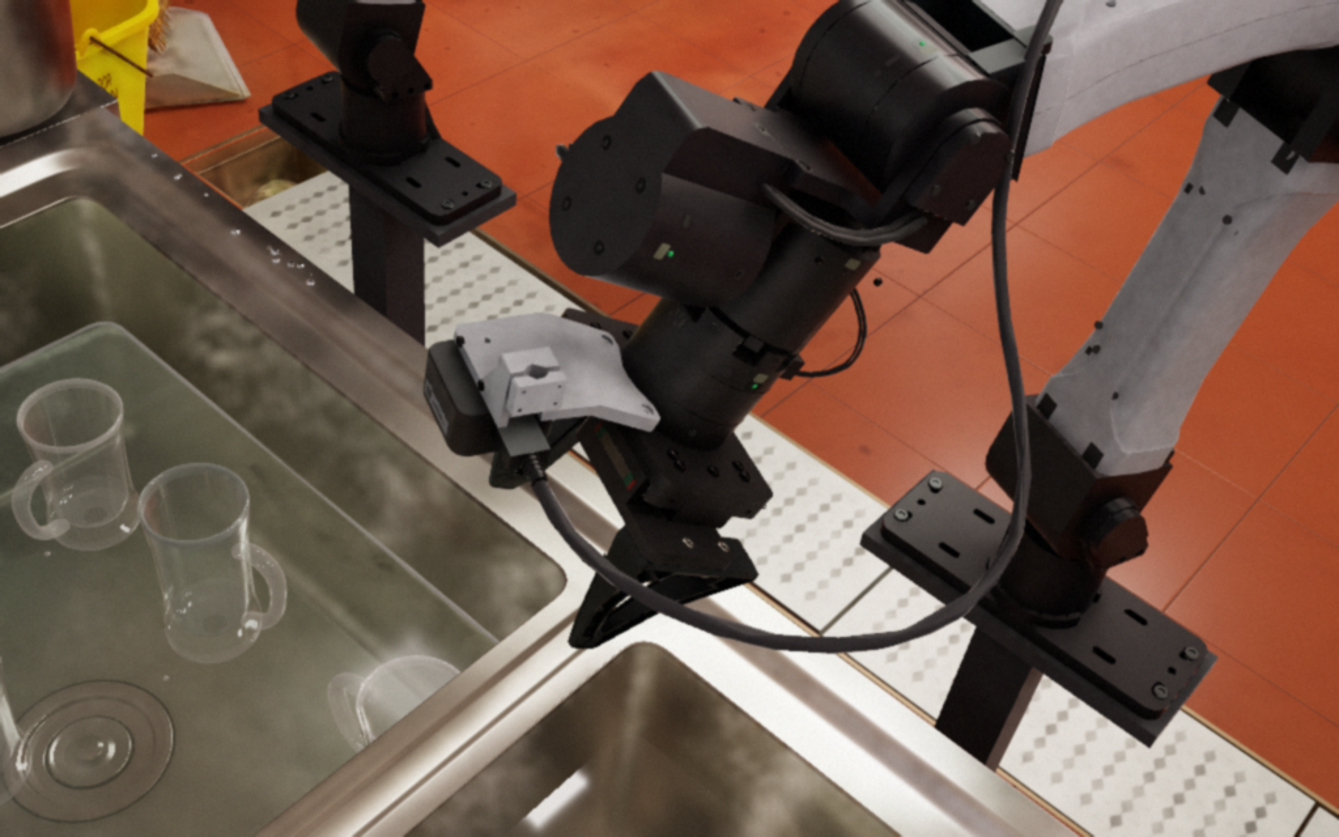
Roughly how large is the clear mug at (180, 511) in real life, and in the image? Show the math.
Real span: about 7.3 cm
Edge pixels: (137, 511), (248, 511)
Span in pixels = 248 - 137 = 111 px
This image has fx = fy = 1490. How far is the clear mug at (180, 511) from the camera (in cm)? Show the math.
Depth = focal length * real span / span in pixels = 1490 * 7.3 / 111 = 98.0 cm
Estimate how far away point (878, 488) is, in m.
2.111
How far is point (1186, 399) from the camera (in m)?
0.773
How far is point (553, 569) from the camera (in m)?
0.905
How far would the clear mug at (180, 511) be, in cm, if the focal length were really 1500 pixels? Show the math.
Depth = focal length * real span / span in pixels = 1500 * 7.3 / 111 = 98.6 cm
